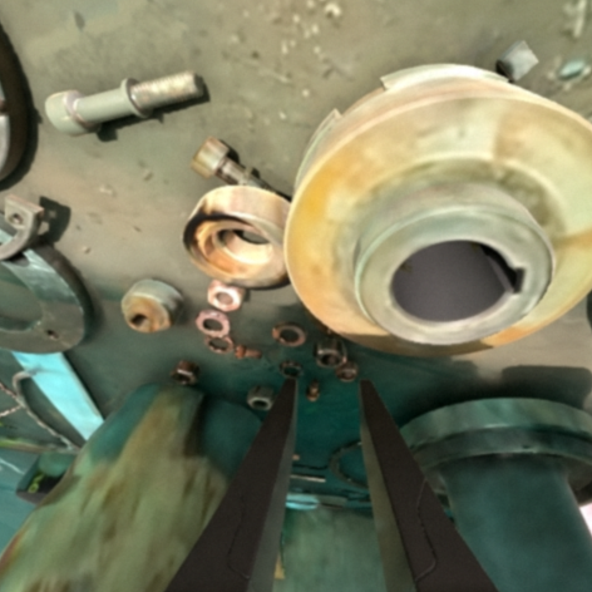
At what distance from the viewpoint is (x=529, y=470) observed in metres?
0.126

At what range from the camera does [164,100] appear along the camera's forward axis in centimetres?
6.2

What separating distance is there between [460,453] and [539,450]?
2.8cm

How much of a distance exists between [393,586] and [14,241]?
143 millimetres

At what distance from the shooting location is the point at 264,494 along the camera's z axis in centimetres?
8.5

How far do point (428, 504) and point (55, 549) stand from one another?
12.1 centimetres

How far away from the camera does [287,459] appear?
0.103 metres

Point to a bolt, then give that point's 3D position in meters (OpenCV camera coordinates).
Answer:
[211,147], at (-0.020, -0.037, 0.066)

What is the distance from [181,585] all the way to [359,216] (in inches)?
3.10

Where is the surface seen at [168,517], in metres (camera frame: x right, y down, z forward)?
(-0.043, 0.074, 0.134)

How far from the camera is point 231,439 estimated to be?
16.2 cm

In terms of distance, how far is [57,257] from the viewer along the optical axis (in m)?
0.112

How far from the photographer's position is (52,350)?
0.151m

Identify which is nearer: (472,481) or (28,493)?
(472,481)

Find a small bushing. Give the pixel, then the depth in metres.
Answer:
[151, 315], 0.112 metres

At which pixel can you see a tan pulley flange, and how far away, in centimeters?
(450, 200), 3.7 centimeters

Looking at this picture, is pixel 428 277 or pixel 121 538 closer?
pixel 428 277

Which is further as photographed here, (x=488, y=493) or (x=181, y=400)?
(x=181, y=400)

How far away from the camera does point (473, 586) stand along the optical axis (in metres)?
0.068

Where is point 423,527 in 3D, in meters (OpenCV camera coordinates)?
(0.030, 0.048, 0.077)
